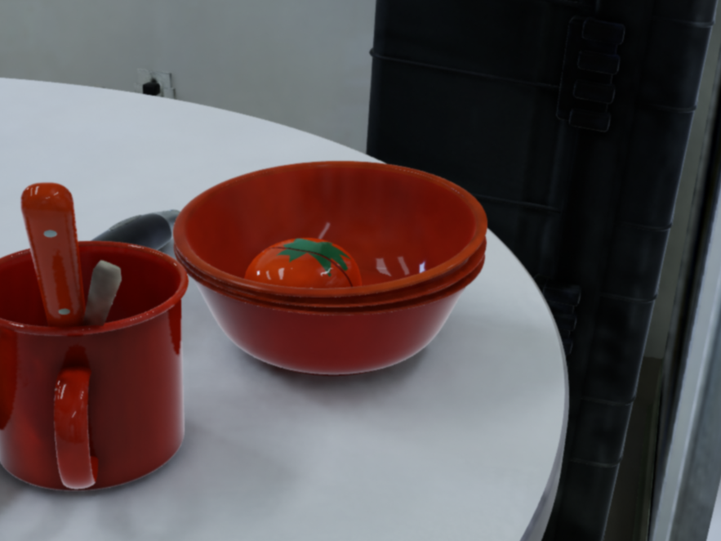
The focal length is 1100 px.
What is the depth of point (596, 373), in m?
1.264
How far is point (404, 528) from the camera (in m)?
0.466
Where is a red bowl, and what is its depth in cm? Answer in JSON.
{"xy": [381, 232], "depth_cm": 64.5}
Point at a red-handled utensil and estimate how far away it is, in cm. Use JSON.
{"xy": [55, 256], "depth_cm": 38.7}
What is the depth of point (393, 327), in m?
0.539
